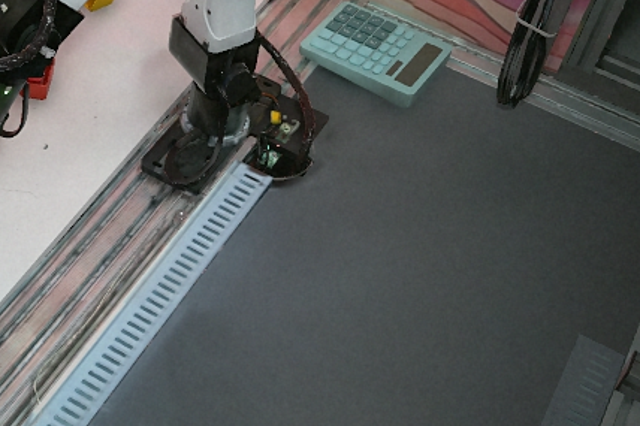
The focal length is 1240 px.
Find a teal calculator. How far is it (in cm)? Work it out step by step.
Pixel: (385, 51)
Endpoints: (320, 23), (433, 79)
Apparent span = √((433 - 320)² + (79 - 23)²) = 126 px
Physical span ≈ 15.0 cm
Distance = focal length · physical span / apparent span = 1240 · 15.0 / 126 = 147.6 cm
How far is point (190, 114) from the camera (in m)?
1.297
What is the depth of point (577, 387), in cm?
113.9
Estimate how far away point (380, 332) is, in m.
1.163
